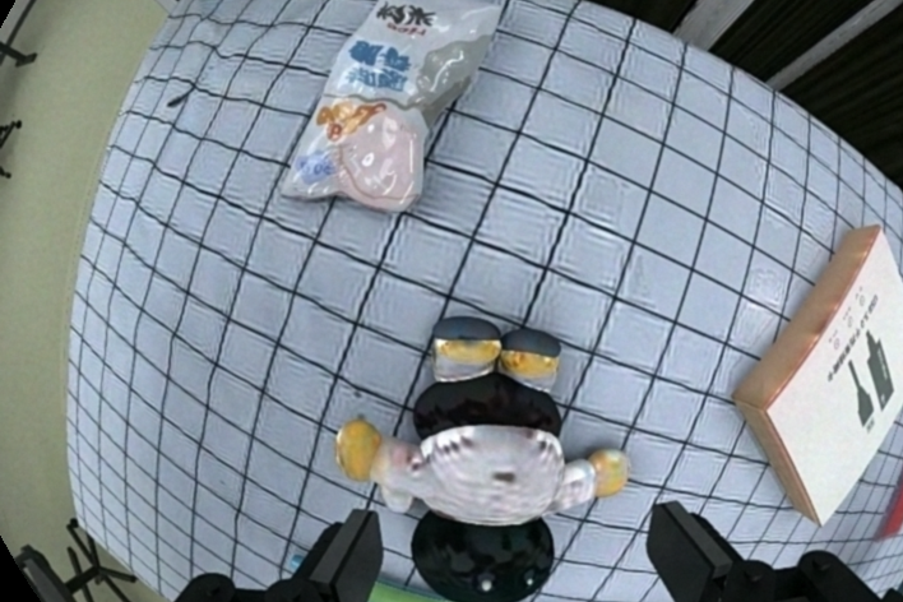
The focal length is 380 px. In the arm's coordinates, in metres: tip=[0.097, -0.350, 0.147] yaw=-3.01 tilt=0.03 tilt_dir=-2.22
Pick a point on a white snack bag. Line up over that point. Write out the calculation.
White snack bag: at (398, 86)
Spot straight below the gripper: (503, 440)
Error right in the picture ≈ -0.064 m
Error up in the picture ≈ 0.203 m
Picture right, in the arm's axes = (cos(yaw), sin(yaw)) = (cos(-3.01), sin(-3.01)) = (-0.991, -0.131)
Picture up, in the arm's axes = (-sin(yaw), cos(yaw)) = (0.131, -0.991)
Move = error right × picture right + error up × picture up = -0.064 × (-0.991, -0.131) + 0.203 × (0.131, -0.991) = (0.090, -0.193) m
Goal = tip + move = (0.097, -0.350) + (0.090, -0.193) = (0.187, -0.543) m
Length of the move = √(0.090² + (-0.193)²) = 0.213 m
Lined up to begin with (within 0.02 m)? 0.213 ≥ 0.02, so no
